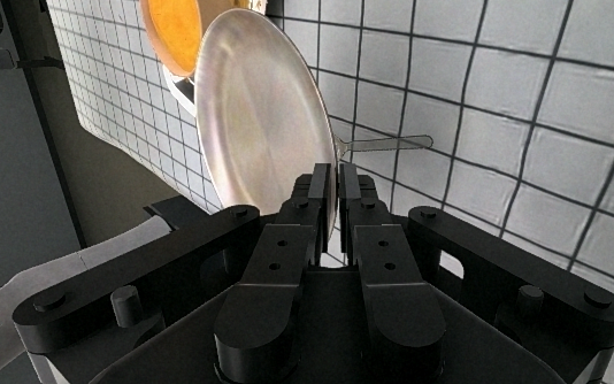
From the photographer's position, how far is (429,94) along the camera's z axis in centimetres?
25.4

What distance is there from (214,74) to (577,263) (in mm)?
255

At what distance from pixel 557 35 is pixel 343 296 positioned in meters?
0.200

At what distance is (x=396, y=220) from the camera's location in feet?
0.385

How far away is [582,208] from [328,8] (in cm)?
23.8

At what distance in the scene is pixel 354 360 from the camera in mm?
65

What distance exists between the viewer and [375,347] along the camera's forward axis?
0.062m

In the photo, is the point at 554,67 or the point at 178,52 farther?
the point at 178,52

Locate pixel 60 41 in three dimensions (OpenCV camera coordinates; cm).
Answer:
(-54.6, -33.8, 90.7)

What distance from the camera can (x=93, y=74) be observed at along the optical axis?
0.803 m

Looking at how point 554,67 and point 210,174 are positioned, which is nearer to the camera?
point 554,67

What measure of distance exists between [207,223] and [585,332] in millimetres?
96

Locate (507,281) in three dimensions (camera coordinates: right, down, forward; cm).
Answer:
(4.8, 2.1, 8.4)

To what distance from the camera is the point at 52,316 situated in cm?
7.8

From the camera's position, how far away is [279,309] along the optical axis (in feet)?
0.215

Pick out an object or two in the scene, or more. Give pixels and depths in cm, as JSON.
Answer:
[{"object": "clear grey spoon", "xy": [428, 143], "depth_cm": 26.4}]

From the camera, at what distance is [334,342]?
69 mm

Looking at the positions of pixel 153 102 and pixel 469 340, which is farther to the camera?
pixel 153 102
